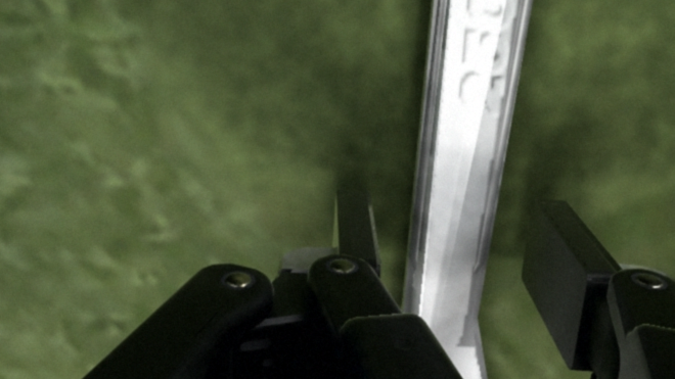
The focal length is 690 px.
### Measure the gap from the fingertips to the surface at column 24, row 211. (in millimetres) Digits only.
110

